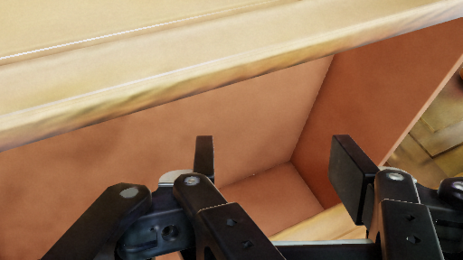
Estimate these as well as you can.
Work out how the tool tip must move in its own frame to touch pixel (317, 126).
Right by 12.2 cm; down by 12.5 cm; forward by 34.8 cm
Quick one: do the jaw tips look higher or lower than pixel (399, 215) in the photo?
Higher
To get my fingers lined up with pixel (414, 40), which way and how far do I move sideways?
Right by 16.5 cm
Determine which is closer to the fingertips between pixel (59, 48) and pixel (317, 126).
Pixel (59, 48)
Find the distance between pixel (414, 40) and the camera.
36.4 cm
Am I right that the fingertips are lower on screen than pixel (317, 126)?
Yes
